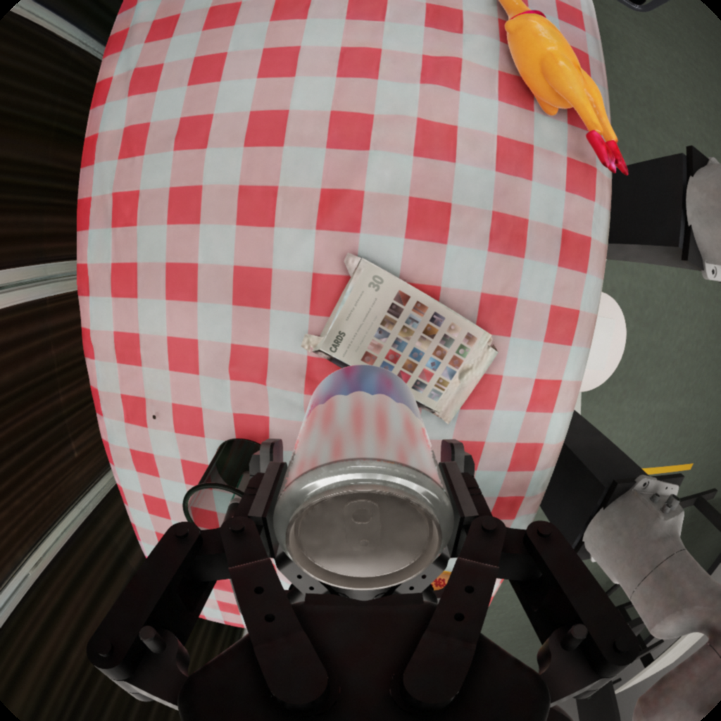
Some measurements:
Prompt: Tell me whether the white card box at (425, 339) is left or right of the end effector.
Response: right

Prompt: Where is the orange rubber chicken at (543, 77) relative to my fingertips, in my own frame? (in cm)
Response: right 16.7, up 27.8, forward 15.2

Prompt: After a 10 centimeters push forward along its pointing axis, is the end effector still shy of the white card box at (425, 339)? Return a boolean.
Response: True

Prompt: In the wrist-mounted camera's picture, how far above or below the tool's aim does the white card box at (425, 339) appear? (in cm)
Response: up 1.6

